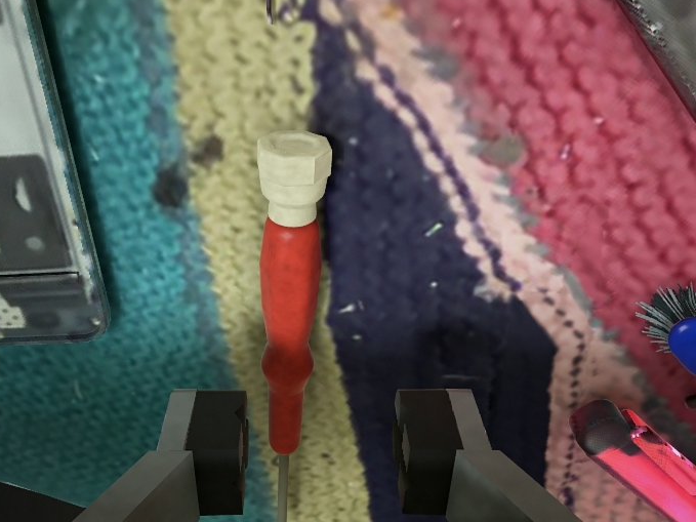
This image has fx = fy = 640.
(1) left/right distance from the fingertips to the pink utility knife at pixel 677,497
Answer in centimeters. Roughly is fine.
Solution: Probably 11 centimetres to the right.
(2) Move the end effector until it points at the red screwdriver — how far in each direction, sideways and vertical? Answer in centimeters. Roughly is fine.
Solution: Correction is 1 centimetre to the left and 3 centimetres up.
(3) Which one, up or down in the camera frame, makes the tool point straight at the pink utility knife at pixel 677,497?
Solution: Needs to go down.
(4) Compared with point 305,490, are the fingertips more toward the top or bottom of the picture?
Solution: The fingertips are closer to the top edge than point 305,490.
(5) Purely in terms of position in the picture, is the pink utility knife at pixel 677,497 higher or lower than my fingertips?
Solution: In the picture, the pink utility knife at pixel 677,497 appears lower than the fingertips.
